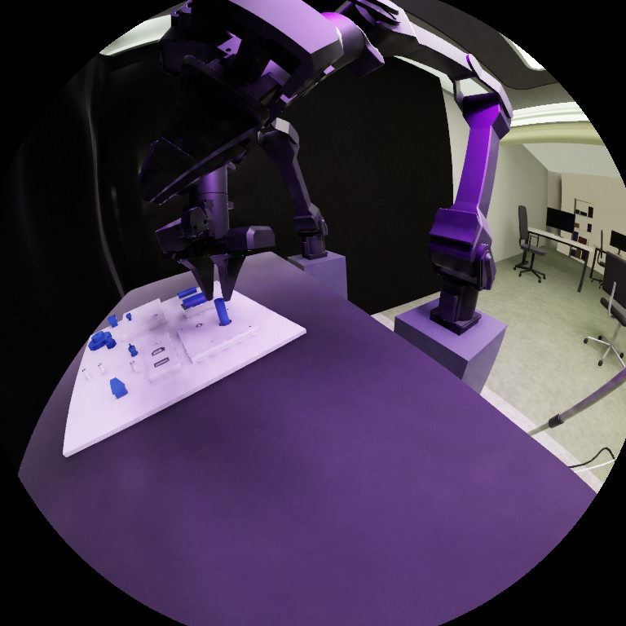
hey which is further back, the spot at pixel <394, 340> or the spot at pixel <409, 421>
the spot at pixel <394, 340>
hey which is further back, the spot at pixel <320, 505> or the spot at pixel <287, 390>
the spot at pixel <287, 390>
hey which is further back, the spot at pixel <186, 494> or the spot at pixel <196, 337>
the spot at pixel <196, 337>
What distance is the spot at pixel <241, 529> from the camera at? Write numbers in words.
one hundred seven millimetres
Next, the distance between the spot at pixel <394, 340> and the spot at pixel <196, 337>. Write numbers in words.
two hundred eighty-five millimetres
